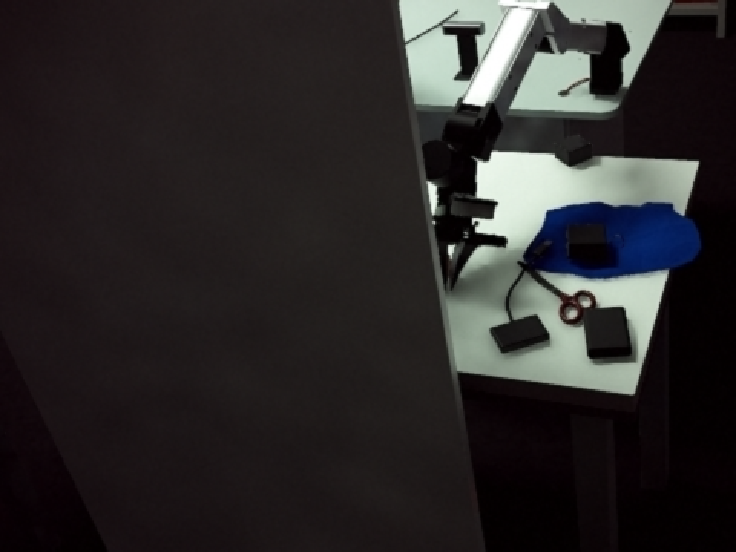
Question: Please tell me whether the black rounded rectangular block at (601, 324) or the black box at (572, 146) is farther from the camera.
[A] the black box
[B] the black rounded rectangular block
Answer: [A] the black box

Question: Please tell me whether the surface at (364, 190) or the blue cloth at (643, 233) is farther from the camera.
[A] the surface at (364, 190)
[B] the blue cloth at (643, 233)
Answer: [B] the blue cloth at (643, 233)

Question: Please tell me whether the surface at (666, 180) or the red handled scissors at (568, 302) is farther from the camera.
[A] the red handled scissors at (568, 302)
[B] the surface at (666, 180)
Answer: [B] the surface at (666, 180)

Question: Please tell me whether the surface at (630, 163) or the surface at (601, 457) is farther from the camera.
[A] the surface at (601, 457)
[B] the surface at (630, 163)
Answer: [B] the surface at (630, 163)

Question: Work out how far the surface at (14, 154) is from the camera's viewpoint.
[A] 0.87 m
[B] 1.43 m
Answer: [B] 1.43 m

Question: As seen in the photo, which lies farther from the camera: the surface at (515, 42) or the surface at (448, 328)?
[A] the surface at (448, 328)
[B] the surface at (515, 42)
Answer: [B] the surface at (515, 42)

